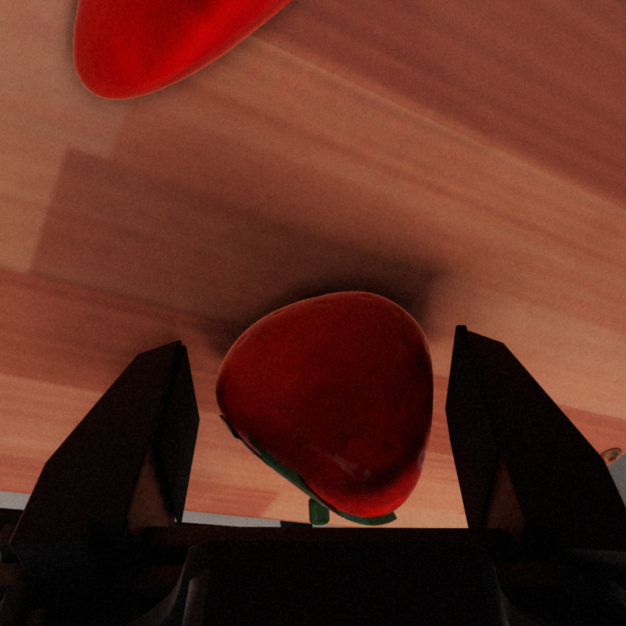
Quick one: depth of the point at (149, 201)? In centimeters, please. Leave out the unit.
11.4
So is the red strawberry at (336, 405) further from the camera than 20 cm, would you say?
No.
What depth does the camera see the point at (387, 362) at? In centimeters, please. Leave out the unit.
11.5
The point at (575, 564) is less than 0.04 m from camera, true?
No.
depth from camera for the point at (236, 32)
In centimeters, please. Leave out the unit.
7.8
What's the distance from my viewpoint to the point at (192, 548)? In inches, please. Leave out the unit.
2.4
